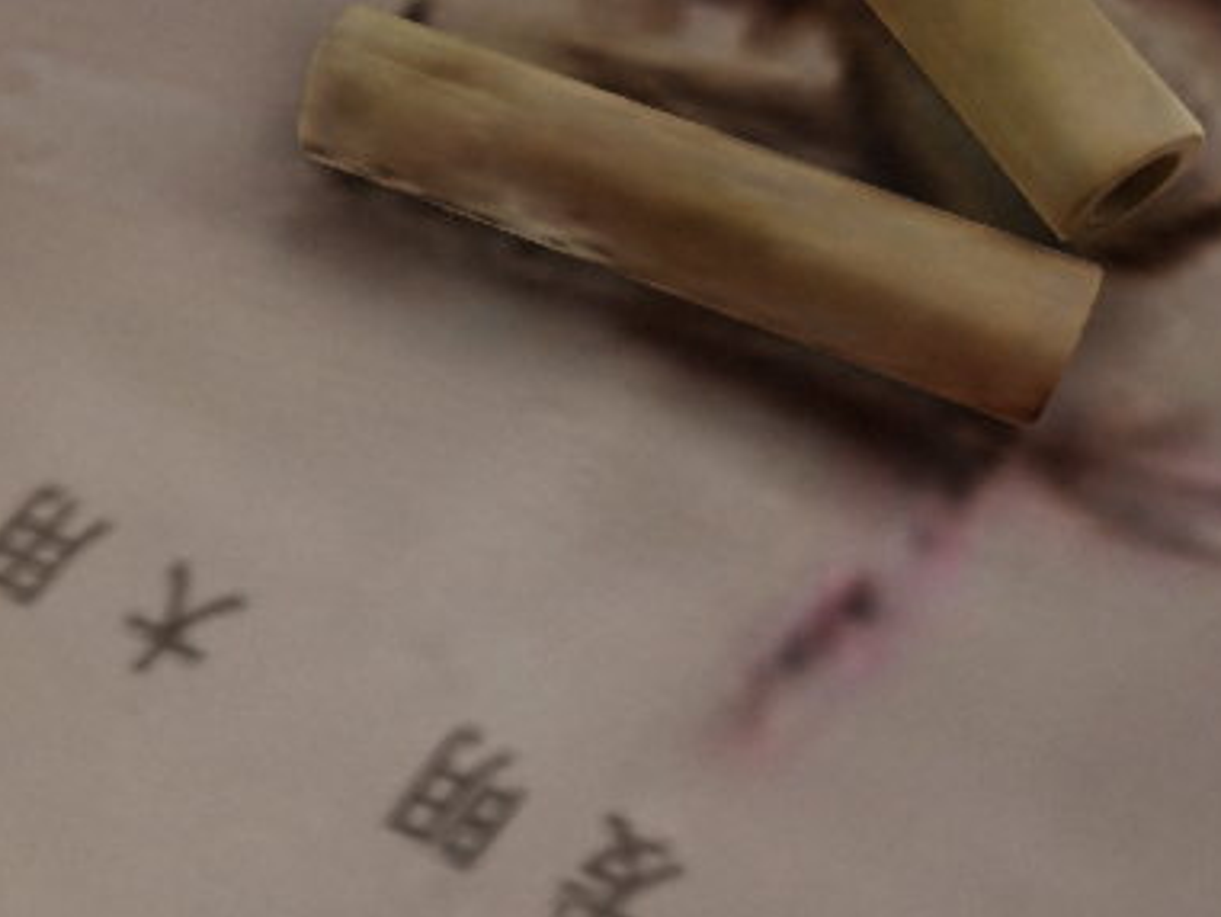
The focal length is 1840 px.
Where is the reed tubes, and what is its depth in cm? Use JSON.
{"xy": [405, 91], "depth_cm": 15.4}
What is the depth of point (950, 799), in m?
0.133
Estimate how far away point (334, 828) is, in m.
0.131
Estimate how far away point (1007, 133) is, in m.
0.158
